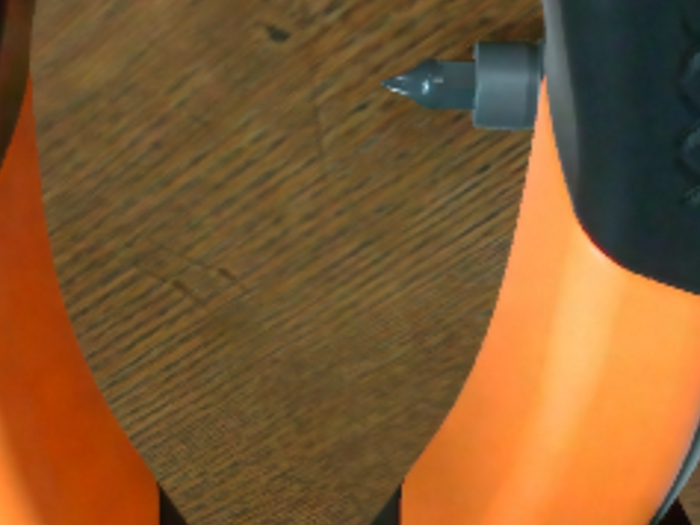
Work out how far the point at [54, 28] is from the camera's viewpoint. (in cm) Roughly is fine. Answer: 17 centimetres
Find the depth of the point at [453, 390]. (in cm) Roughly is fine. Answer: 22 centimetres
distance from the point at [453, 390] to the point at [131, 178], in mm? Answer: 68 millimetres
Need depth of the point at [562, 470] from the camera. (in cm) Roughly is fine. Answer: 7 centimetres
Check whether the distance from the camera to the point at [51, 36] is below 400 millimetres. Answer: Yes
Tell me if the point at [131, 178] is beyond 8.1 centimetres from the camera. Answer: Yes
